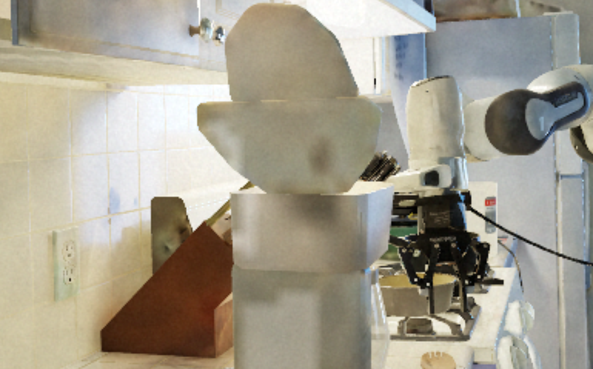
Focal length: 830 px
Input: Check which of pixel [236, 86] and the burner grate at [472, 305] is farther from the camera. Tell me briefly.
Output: The burner grate at [472, 305], by depth.
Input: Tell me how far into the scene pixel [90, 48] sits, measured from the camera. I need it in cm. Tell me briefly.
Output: Estimated at 83.9cm.
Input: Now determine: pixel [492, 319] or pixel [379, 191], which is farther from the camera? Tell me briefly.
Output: Pixel [492, 319] is further.
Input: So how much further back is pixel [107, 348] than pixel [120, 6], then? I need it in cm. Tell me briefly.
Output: About 53.8cm.
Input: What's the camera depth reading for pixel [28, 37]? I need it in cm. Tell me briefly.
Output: It's about 74.5cm away.
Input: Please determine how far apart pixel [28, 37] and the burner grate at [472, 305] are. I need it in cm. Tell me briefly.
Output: It comes to 115.3cm.
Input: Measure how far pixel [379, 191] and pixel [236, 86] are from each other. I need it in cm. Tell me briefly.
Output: ~21.1cm
